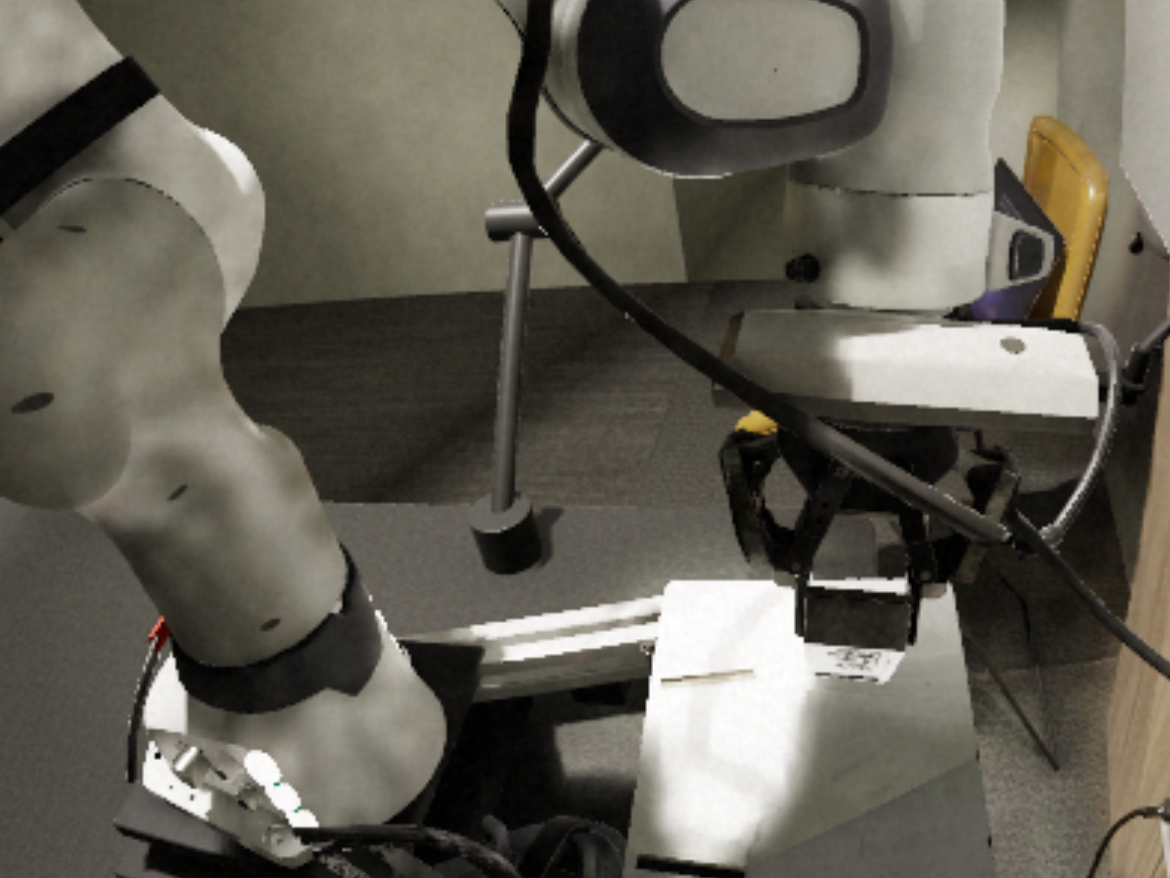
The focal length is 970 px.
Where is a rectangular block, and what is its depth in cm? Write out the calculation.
Pixel: (855, 620)
Endpoints: (804, 630), (907, 638)
Span in the image = sqrt((907 - 804)^2 + (638 - 630)^2) = 103 px
Real span ≈ 5.0 cm
Distance from the camera = focal length * real span / span in the image = 970 * 5.0 / 103 = 47.1 cm
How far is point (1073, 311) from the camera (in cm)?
112.6
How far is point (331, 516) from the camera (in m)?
0.904
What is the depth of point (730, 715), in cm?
57.3
